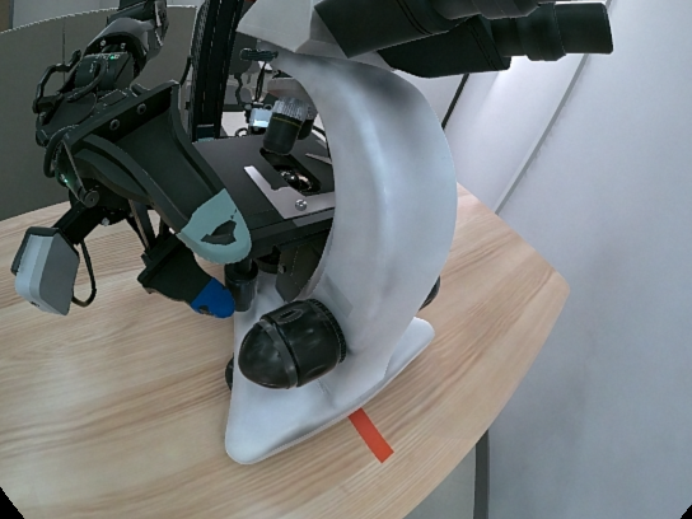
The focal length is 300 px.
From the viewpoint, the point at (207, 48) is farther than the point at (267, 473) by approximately 0.16m.
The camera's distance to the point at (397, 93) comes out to 0.14m.
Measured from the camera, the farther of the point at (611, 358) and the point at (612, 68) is the point at (612, 68).
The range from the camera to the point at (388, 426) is 0.28m.
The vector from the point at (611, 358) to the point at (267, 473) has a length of 0.86m.
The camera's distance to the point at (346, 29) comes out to 0.09m.
